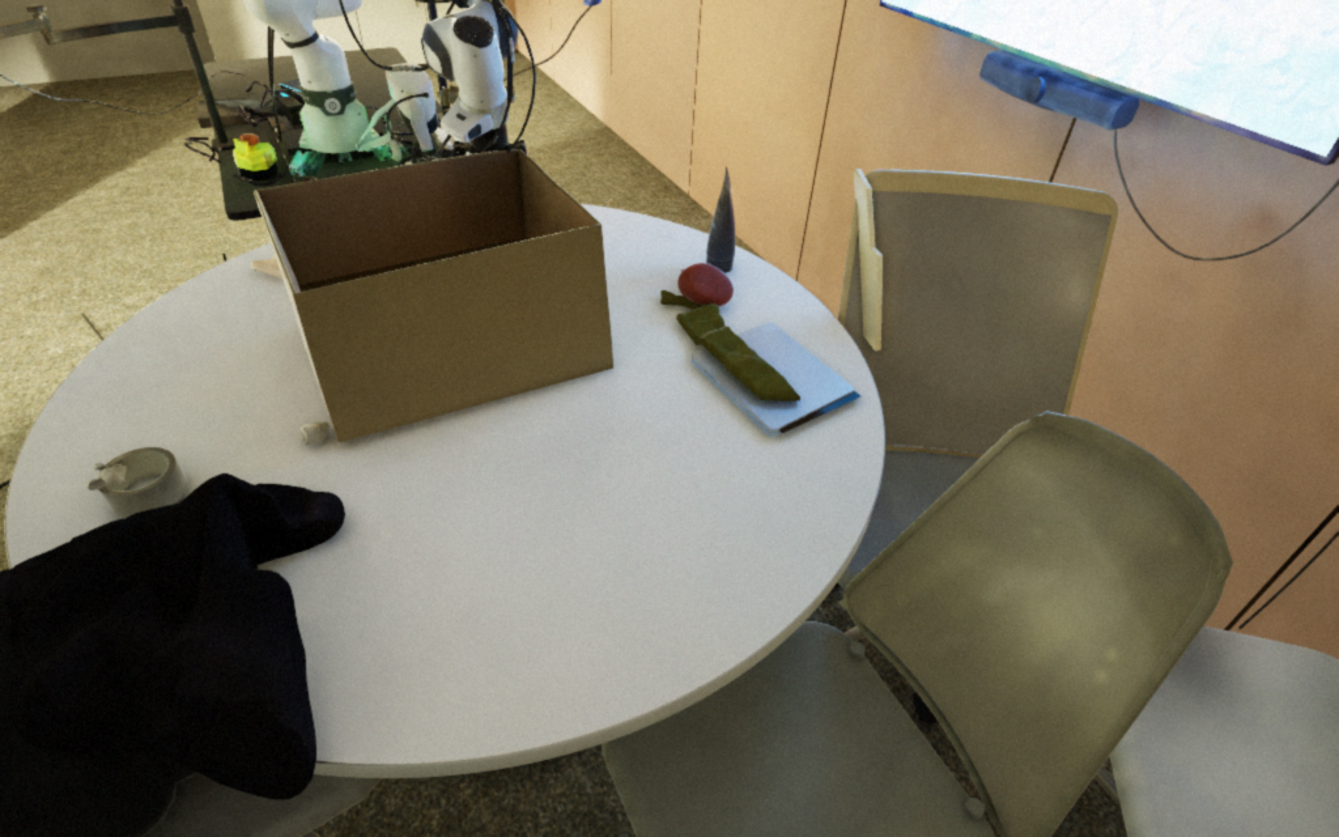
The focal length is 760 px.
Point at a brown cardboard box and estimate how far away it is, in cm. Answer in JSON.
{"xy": [419, 253], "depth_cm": 142.8}
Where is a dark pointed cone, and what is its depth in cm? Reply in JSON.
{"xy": [719, 224], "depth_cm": 153.9}
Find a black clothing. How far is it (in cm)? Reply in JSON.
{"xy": [119, 623], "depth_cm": 78.1}
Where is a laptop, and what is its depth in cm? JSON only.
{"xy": [817, 400], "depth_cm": 127.8}
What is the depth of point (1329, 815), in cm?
107.1
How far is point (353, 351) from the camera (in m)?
1.088
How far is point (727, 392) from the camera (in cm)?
129.4
